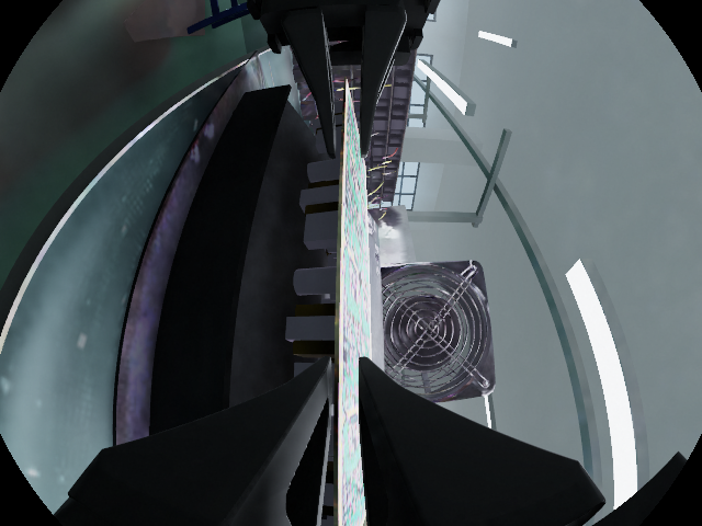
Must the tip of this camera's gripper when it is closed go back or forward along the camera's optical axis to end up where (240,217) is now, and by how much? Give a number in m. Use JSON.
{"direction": "forward", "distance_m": 0.028}

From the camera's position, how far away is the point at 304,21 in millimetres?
88

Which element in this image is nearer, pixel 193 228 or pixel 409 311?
pixel 193 228

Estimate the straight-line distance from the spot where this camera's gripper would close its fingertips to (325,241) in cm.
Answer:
6.1

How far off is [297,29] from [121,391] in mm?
172

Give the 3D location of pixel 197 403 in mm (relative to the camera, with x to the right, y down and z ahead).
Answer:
(-58, 54, 81)

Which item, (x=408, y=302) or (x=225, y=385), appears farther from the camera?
(x=408, y=302)

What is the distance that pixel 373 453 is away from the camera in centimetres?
6.1

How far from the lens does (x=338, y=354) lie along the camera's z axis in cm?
8.7

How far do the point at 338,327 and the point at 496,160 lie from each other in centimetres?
121.9

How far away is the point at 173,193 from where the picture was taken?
11.1 cm

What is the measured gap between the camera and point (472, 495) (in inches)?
0.63

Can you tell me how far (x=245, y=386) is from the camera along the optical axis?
0.342ft

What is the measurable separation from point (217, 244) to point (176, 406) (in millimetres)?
72

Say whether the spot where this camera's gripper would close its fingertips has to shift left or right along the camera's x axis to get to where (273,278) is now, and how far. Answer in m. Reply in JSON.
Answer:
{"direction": "left", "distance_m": 0.039}

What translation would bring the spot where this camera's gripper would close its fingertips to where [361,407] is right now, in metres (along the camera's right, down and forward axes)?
(0.005, 0.006, -0.015)

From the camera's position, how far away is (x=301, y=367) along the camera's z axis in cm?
9.9

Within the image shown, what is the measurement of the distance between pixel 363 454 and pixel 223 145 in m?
0.171

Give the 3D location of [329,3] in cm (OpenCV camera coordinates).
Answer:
(-1.0, -12.2, 8.4)

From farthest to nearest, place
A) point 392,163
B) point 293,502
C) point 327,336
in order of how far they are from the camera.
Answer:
point 392,163, point 327,336, point 293,502

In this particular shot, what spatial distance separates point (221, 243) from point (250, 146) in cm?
6.6

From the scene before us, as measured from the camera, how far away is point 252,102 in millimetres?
163

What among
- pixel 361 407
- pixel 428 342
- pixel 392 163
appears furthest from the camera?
pixel 392 163

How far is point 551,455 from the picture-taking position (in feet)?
0.060

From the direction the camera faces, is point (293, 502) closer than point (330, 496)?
Yes

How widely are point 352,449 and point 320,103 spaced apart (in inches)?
6.13

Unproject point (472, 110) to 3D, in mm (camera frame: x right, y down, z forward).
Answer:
(608, -768, 1104)
